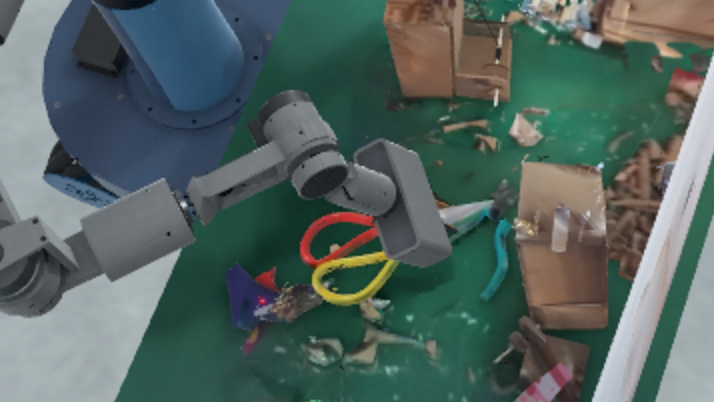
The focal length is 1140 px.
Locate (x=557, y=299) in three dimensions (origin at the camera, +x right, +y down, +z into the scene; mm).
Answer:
(232, 114, 1328)

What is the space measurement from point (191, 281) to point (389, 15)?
0.444m

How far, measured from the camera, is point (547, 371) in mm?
1397

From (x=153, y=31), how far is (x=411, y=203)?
67.6cm

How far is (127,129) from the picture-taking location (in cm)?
206.1

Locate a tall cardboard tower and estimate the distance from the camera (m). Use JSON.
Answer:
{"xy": [571, 203], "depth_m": 1.162}

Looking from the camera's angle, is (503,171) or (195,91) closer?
(503,171)

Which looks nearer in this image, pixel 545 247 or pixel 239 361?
pixel 545 247

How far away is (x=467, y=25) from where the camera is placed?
1.535 meters

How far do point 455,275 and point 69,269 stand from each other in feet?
1.777

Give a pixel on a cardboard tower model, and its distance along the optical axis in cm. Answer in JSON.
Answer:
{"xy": [461, 49], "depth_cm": 154.7}

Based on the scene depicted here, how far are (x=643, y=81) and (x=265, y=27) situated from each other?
2.652 ft

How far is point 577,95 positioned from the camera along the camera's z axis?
5.007 feet

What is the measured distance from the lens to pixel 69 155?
2.144 meters

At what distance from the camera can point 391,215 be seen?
1275 millimetres

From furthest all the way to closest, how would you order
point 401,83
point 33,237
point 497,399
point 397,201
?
1. point 401,83
2. point 497,399
3. point 397,201
4. point 33,237

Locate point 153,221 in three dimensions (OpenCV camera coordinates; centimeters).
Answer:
(-19.8, 1.9, 111.9)

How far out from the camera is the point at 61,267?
44.55 inches

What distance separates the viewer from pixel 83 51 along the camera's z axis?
2076 millimetres
